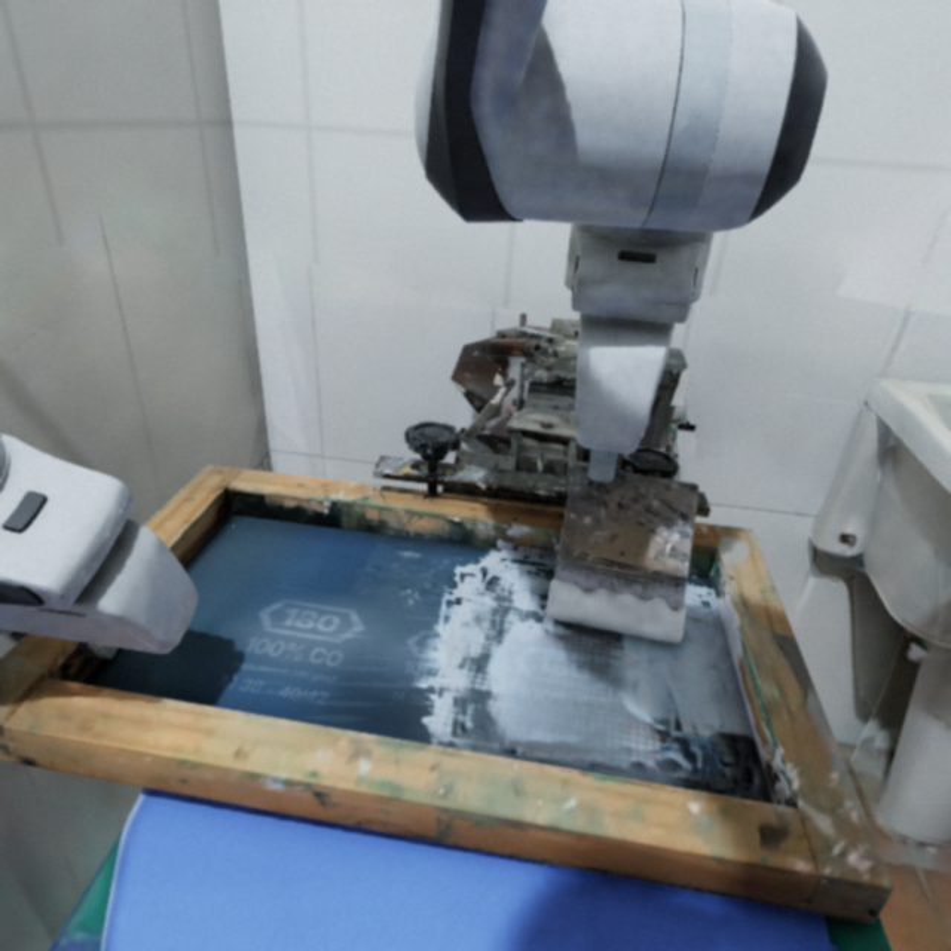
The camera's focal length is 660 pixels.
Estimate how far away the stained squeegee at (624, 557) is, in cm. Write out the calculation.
True size ≈ 12.0 cm
Endpoints: (612, 631), (639, 474)
Size in the image = √((639 − 612)² + (631 − 474)²) = 159 px
Distance from the camera = focal length × true size / size in the image = 660 × 12.0 / 159 = 49.8 cm
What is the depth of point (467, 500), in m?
0.577
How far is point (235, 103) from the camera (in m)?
1.021
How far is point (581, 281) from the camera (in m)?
0.355
